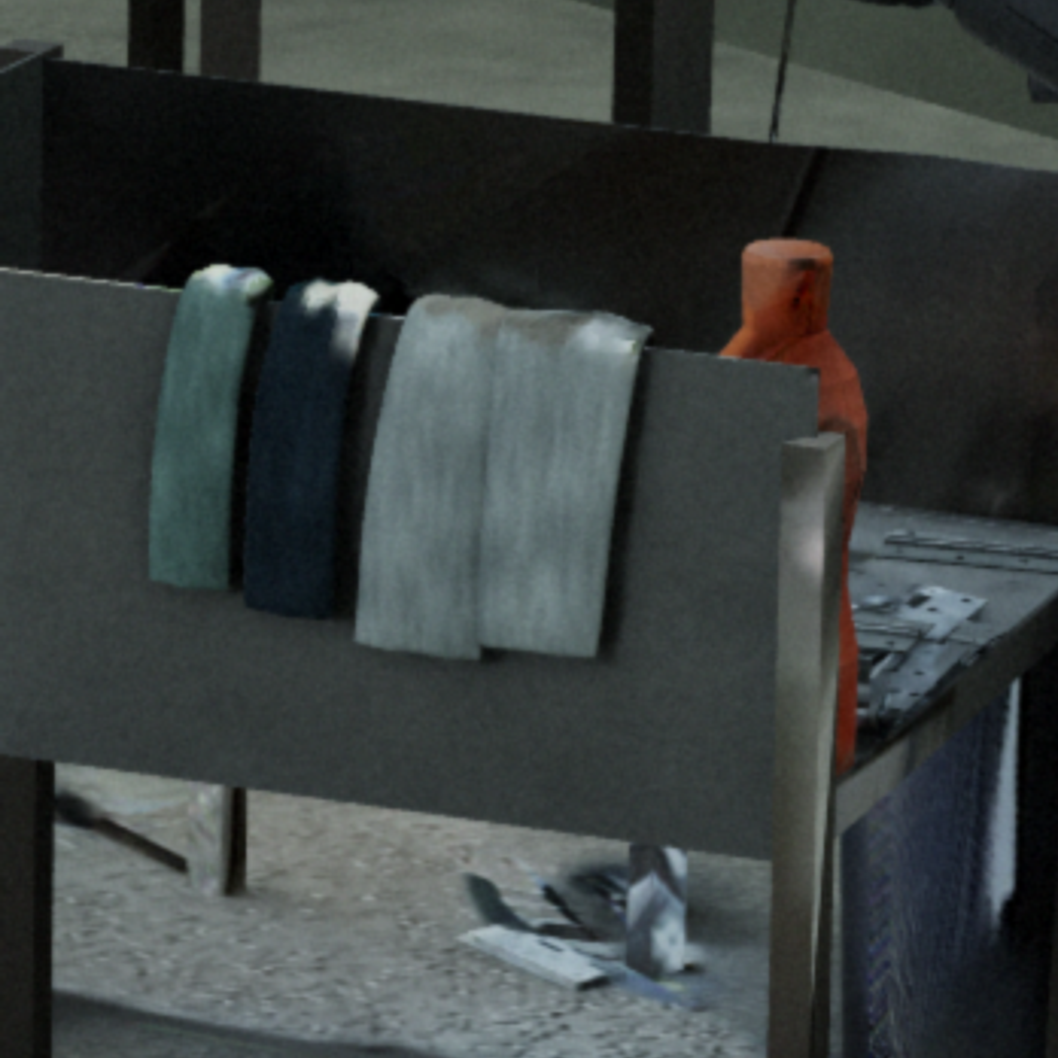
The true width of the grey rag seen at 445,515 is 13 cm.
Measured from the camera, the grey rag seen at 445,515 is 395 cm away.
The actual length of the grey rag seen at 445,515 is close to 18 cm.
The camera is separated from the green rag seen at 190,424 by 398 cm.
